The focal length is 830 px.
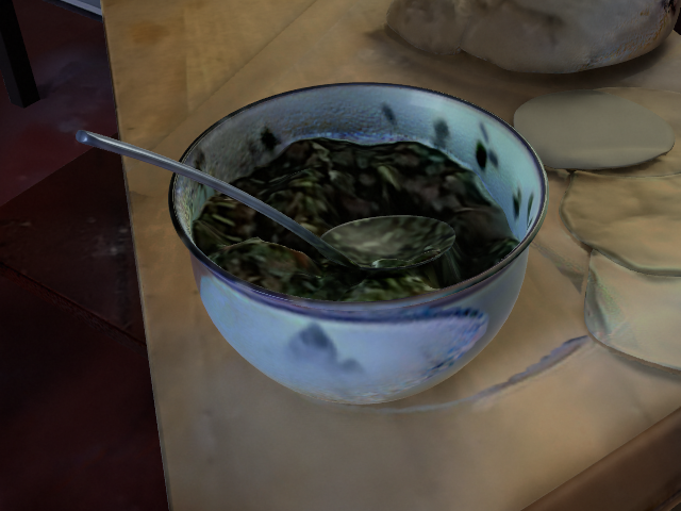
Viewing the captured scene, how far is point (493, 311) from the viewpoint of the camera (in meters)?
0.315

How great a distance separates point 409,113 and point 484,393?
0.134m

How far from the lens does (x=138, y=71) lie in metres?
0.594

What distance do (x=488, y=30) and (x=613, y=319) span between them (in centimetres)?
24.6

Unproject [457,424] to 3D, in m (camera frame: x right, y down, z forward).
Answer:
(0.050, 0.072, 0.354)

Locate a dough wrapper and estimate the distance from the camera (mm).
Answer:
(579,121), 508 mm

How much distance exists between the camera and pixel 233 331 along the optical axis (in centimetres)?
32.1

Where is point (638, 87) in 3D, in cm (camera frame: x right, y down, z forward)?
(19.4, -10.9, 54.0)

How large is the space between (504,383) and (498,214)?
7.6 cm

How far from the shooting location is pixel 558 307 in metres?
0.401

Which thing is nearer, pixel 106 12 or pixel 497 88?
pixel 497 88

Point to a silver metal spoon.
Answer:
[384, 231]

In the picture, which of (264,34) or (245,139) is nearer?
(245,139)

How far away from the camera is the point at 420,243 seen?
1.160 ft

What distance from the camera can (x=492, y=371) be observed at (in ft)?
1.227

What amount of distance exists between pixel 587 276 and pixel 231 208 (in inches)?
7.17

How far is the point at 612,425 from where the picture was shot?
1.145ft

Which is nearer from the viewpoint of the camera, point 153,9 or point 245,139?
point 245,139

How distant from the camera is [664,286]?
0.404 m
